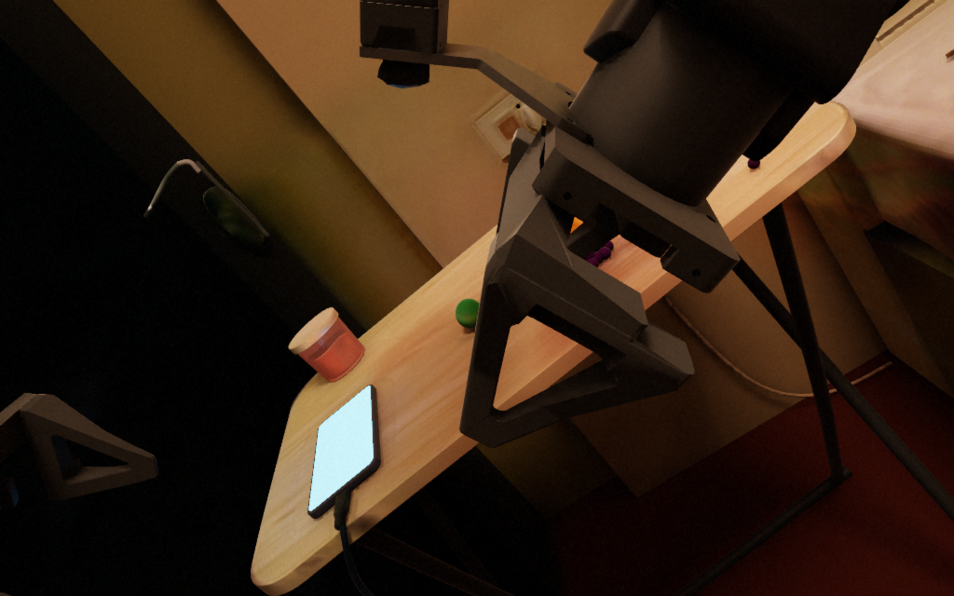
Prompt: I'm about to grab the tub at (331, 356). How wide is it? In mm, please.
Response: 61

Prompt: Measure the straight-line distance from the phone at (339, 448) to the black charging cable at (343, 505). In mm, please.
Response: 93

